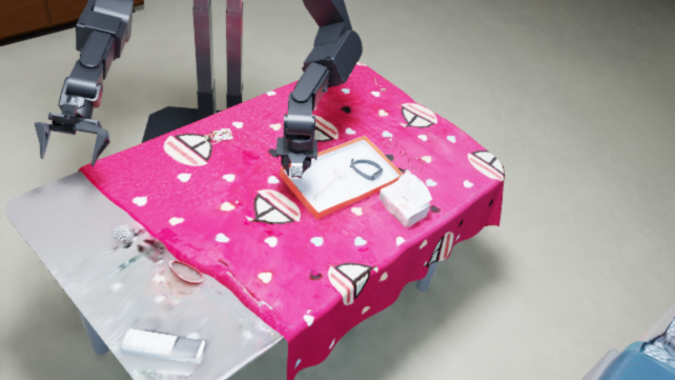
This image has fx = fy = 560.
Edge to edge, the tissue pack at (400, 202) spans 12 cm.
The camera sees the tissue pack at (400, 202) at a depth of 153 cm.
